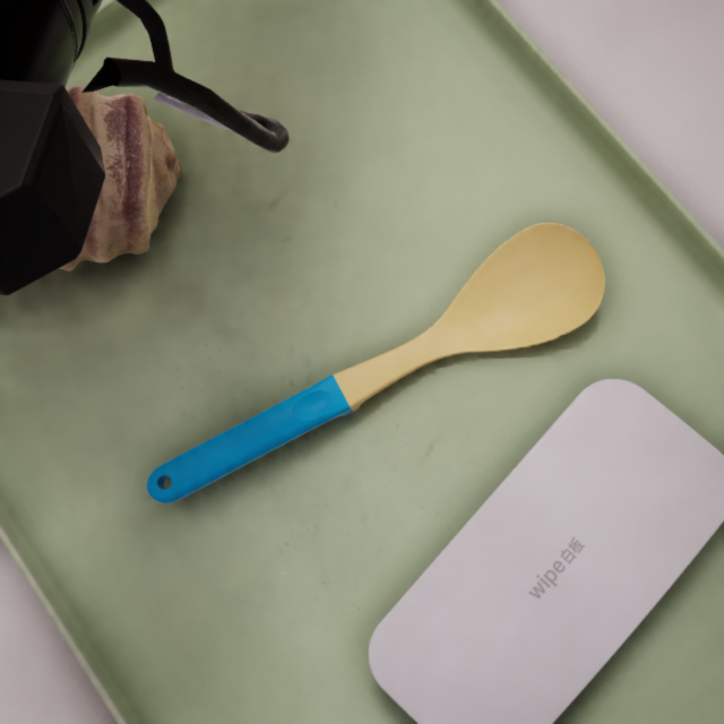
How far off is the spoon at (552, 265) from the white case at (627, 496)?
approximately 3.5in
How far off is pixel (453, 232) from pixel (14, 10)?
approximately 8.5in
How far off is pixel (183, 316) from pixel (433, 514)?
approximately 4.7in
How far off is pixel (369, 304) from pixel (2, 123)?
approximately 8.4in
